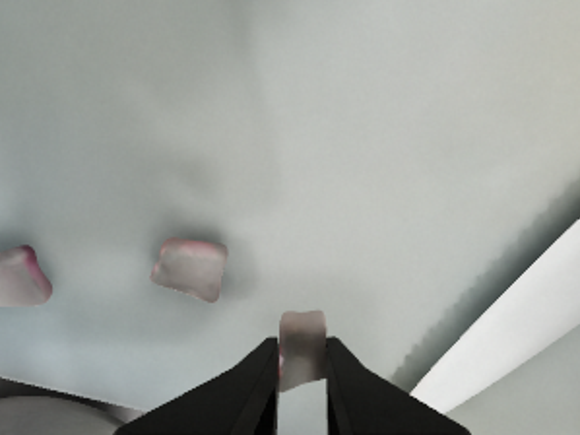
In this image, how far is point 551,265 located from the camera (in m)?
0.194

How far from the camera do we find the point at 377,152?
0.190 metres

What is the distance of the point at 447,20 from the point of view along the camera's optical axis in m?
0.170

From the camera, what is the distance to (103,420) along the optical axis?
285mm

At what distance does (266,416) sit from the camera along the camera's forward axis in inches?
6.27

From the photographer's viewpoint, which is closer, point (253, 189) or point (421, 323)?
point (253, 189)

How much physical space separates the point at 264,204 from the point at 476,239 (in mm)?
68

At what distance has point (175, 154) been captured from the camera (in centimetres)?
19.3

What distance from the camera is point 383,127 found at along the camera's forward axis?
18.6 cm

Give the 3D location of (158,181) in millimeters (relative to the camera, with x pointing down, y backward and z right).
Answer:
(-11, -198, -40)

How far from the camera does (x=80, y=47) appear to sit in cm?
17.9

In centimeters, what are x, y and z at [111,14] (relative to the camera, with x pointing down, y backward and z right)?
(-5.3, -17.4, -4.7)

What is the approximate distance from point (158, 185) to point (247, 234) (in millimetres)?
31

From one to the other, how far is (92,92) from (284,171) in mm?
59

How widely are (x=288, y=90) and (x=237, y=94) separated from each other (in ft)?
0.047

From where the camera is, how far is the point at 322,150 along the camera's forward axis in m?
0.190

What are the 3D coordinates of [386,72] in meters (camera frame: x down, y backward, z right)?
(-0.039, -0.178, 0.027)

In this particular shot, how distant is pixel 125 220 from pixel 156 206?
0.012 m

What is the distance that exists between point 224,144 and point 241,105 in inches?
0.52
